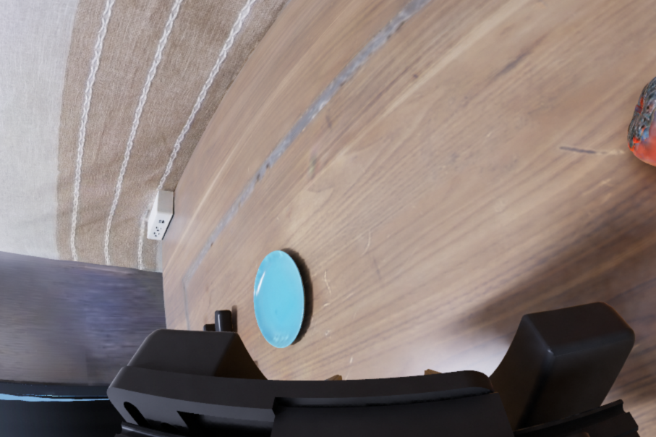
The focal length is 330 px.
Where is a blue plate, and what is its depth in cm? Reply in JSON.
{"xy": [286, 309], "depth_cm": 31.8}
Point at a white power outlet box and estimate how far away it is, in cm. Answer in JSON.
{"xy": [160, 213], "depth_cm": 68.5}
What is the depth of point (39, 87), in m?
0.32
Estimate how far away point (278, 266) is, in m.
0.34
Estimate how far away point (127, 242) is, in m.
0.79
